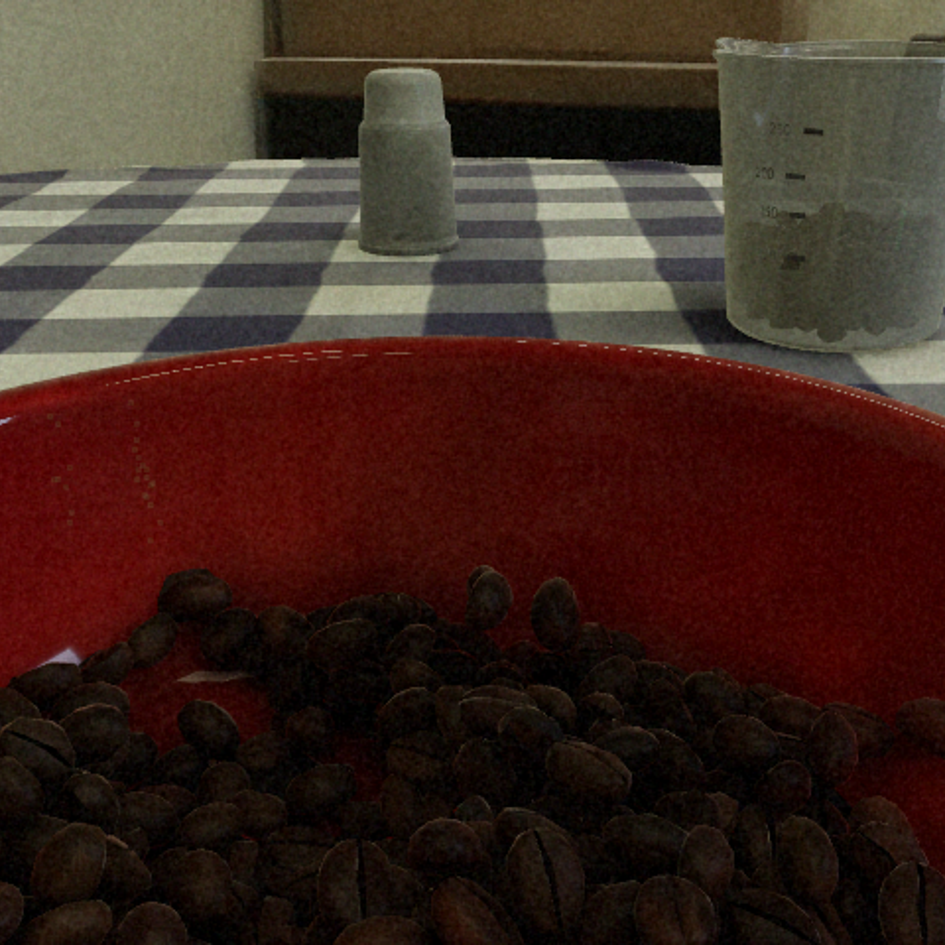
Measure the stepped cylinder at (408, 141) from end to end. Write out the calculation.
Real span ~ 7.2 cm
Edge pixels: (408, 69), (408, 255)
Span in pixels = 255 - 69 = 186 px
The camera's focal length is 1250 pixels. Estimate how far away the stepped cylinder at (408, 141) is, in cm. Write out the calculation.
Depth = focal length * real span / span in pixels = 1250 * 7.2 / 186 = 48.4 cm
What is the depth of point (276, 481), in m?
0.194
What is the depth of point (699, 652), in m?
0.183
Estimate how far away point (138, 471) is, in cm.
18.5
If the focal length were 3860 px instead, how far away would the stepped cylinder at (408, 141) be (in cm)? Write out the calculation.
Depth = focal length * real span / span in pixels = 3860 * 7.2 / 186 = 149.4 cm
